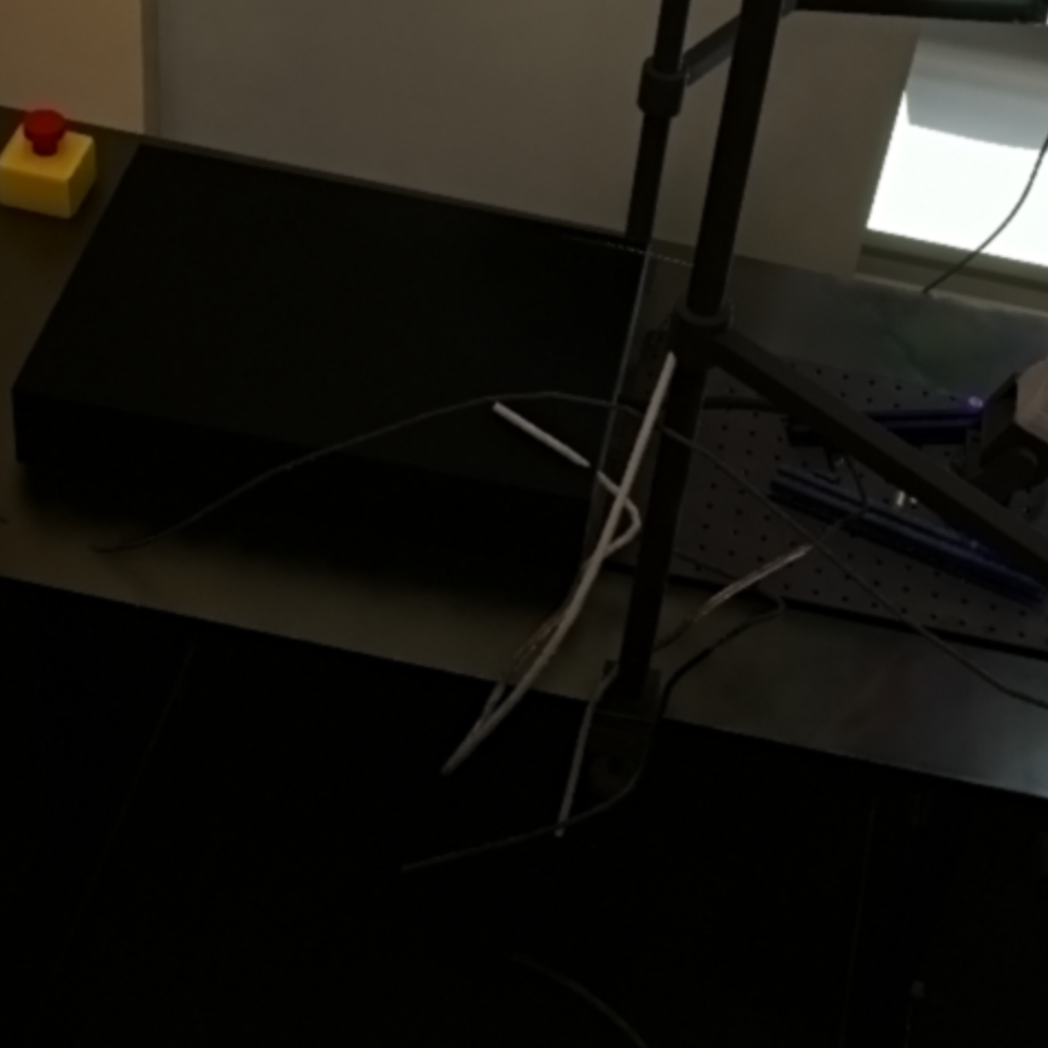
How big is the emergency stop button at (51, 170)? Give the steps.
True span ≈ 8.5 cm
Endpoints: (6, 144), (88, 192)
Apparent span = √((88 - 6)² + (192 - 144)²) = 95 px
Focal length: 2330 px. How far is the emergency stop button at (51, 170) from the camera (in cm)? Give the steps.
Distance = focal length × true span / apparent span = 2330 × 8.5 / 95 = 208.5 cm
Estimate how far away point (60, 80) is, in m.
2.581
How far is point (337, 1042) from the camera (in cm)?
258.5
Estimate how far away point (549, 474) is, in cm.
191.9
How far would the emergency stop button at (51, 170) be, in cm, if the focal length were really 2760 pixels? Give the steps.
Distance = focal length × true span / apparent span = 2760 × 8.5 / 95 = 246.9 cm
